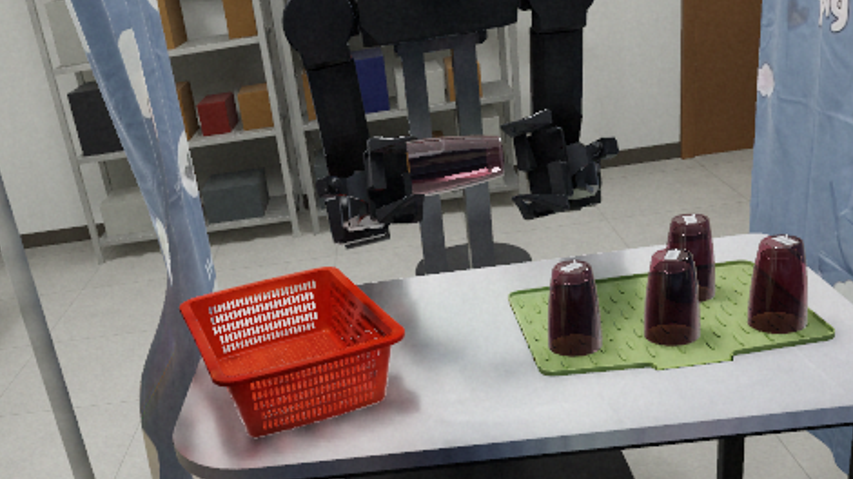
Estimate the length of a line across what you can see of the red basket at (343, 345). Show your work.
Physical span ≈ 26.6 cm
Edge pixels: (209, 373), (393, 320)
Span in the image = √((393 - 209)² + (373 - 320)²) = 191 px
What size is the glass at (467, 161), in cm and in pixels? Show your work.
Physical span ≈ 12.3 cm
Edge pixels: (410, 169), (504, 157)
Span in the image = √((504 - 410)² + (169 - 157)²) = 95 px
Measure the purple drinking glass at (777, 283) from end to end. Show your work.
Physical span ≈ 13.7 cm
Edge pixels: (777, 234), (777, 333)
Span in the image = 333 - 234 = 99 px
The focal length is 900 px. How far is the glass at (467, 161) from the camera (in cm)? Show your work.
Depth = focal length · physical span / span in the image = 900 · 12.3 / 95 = 116.5 cm
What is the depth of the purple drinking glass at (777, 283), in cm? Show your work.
Depth = focal length · physical span / span in the image = 900 · 13.7 / 99 = 124.5 cm
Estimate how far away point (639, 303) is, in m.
1.418
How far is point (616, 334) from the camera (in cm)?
133.6
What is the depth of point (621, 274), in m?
1.537
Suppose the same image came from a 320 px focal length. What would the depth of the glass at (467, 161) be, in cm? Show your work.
Depth = focal length · physical span / span in the image = 320 · 12.3 / 95 = 41.4 cm
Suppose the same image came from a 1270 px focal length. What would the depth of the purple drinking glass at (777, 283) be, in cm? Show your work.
Depth = focal length · physical span / span in the image = 1270 · 13.7 / 99 = 175.7 cm
